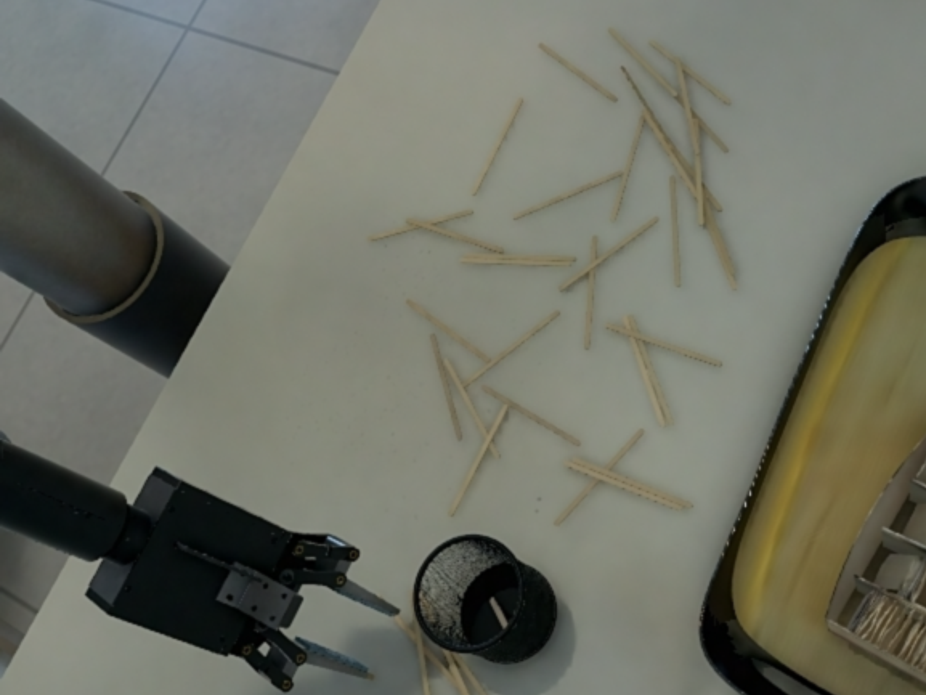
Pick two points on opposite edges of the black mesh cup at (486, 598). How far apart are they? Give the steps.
Actual size ≈ 8.4 cm
Edge pixels: (468, 653), (504, 545)
Size in pixels = √((504 − 468)² + (653 − 545)²) = 114 px
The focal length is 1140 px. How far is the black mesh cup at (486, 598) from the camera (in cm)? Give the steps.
Distance from the camera = focal length × actual size ÷ size in pixels = 1140 × 8.4 ÷ 114 = 84.0 cm
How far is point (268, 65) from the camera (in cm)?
236.5
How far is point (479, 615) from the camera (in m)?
0.95
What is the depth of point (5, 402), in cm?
230.8
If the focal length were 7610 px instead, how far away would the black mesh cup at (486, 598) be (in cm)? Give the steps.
Distance from the camera = focal length × actual size ÷ size in pixels = 7610 × 8.4 ÷ 114 = 560.7 cm
